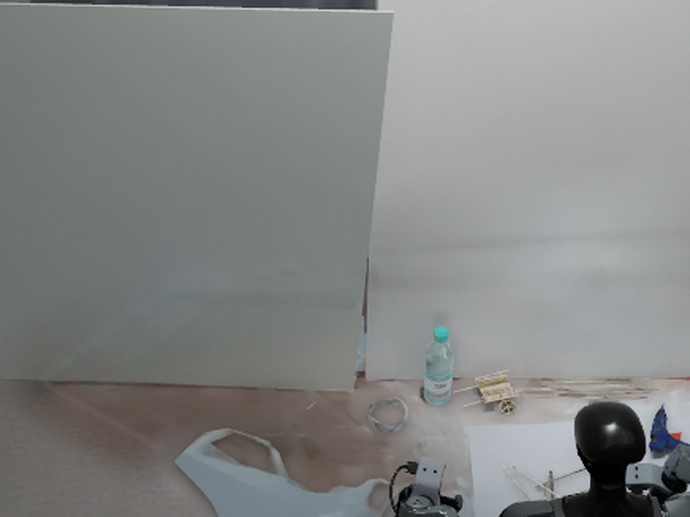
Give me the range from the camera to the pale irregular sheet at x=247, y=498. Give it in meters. 2.34
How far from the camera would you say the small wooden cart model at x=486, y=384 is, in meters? 2.57
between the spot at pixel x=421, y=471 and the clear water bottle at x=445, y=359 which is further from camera clear water bottle at x=445, y=359
